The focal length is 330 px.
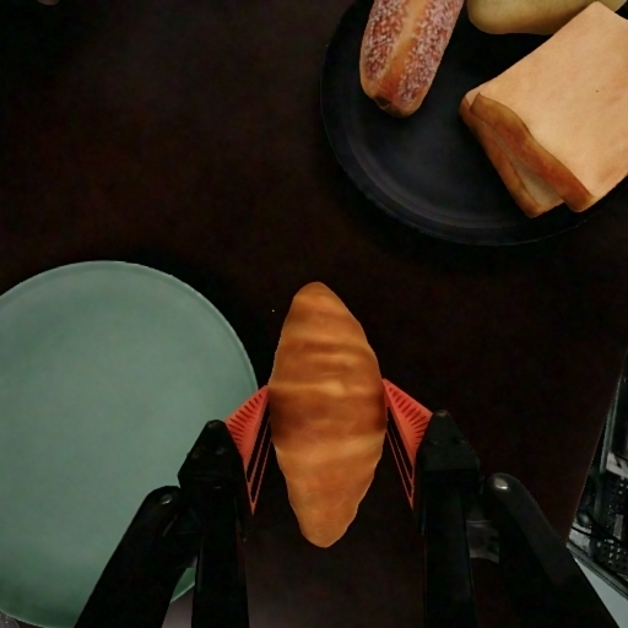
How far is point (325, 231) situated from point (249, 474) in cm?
19.9

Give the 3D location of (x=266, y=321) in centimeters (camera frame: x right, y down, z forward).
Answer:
(-3.9, 0.7, 27.1)

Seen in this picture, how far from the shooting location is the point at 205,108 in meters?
0.297

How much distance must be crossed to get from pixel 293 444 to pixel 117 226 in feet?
0.805

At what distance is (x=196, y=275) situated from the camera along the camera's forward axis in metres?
0.279

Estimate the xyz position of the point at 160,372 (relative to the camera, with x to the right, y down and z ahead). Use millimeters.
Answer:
(-123, 46, 264)

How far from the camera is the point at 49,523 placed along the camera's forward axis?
25.3 cm

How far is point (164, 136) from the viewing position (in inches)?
11.63

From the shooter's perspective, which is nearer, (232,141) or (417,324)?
(417,324)

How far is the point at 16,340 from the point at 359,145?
326mm

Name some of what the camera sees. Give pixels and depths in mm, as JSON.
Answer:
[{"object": "sliced toast bread", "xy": [546, 90], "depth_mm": 230}, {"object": "sugared bread roll", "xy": [400, 76], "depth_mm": 239}, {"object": "croissant", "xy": [325, 465], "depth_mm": 170}]

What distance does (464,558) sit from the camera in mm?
90

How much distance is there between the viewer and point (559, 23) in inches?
10.09

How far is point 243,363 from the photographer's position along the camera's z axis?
25.1 cm

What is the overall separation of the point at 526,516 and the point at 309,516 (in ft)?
0.367

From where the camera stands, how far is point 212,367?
262mm

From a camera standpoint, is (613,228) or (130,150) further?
(130,150)
